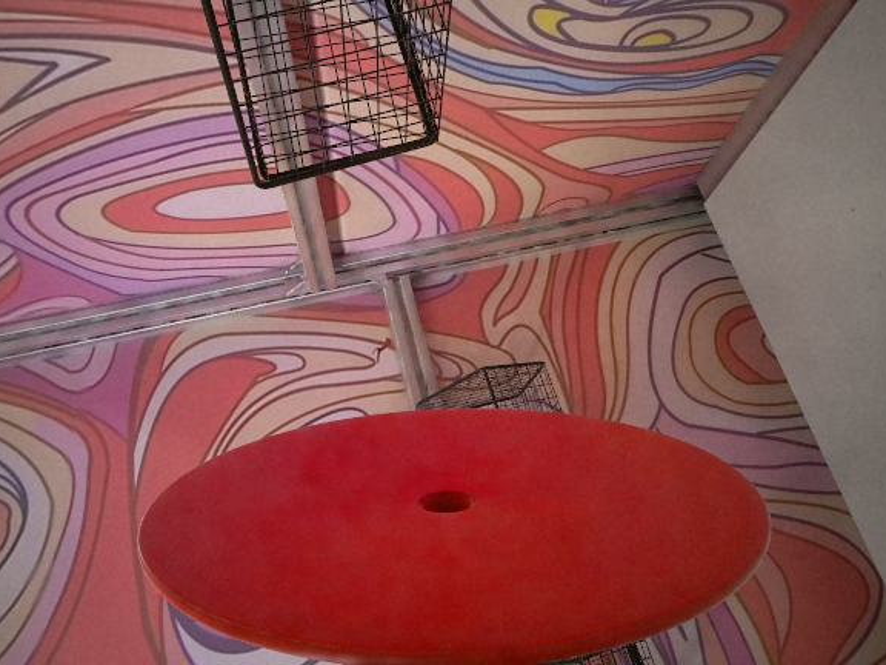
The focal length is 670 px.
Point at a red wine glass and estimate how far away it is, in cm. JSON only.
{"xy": [322, 508], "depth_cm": 8.5}
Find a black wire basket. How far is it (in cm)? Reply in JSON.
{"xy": [423, 106], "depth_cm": 32.3}
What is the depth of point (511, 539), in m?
0.07
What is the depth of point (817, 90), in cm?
56.4
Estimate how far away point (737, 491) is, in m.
0.08
